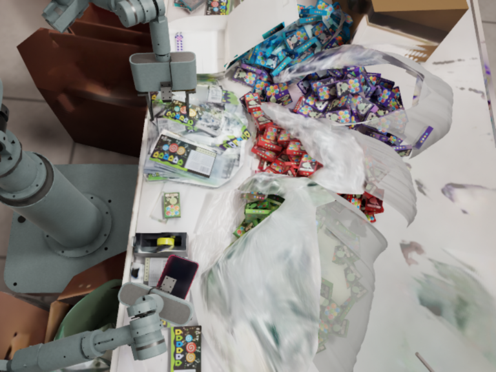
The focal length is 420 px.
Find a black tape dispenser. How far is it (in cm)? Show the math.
Location: (144, 243)
Edges: (131, 244), (188, 244)
Size in the image = 188 - 131 = 57 px
Real size ≈ 15.6 cm
Depth = focal length × real size / size in the image = 420 × 15.6 / 57 = 114.9 cm
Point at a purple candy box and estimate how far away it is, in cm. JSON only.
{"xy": [378, 94], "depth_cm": 128.7}
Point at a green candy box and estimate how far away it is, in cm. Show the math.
Location: (175, 212)
Edges: (171, 192), (172, 218)
Size in the image = √((172 - 171)² + (218 - 192)²) = 26 px
Real size ≈ 8.0 cm
Depth = focal length × real size / size in the image = 420 × 8.0 / 26 = 129.2 cm
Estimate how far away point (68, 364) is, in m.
0.765
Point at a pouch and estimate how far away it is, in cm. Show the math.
Location: (179, 152)
Edges: (155, 146), (212, 164)
Size in the image = √((212 - 155)² + (164 - 146)²) = 60 px
Real size ≈ 18.8 cm
Depth = focal length × real size / size in the image = 420 × 18.8 / 60 = 131.6 cm
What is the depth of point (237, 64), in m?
1.457
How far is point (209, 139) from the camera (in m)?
1.302
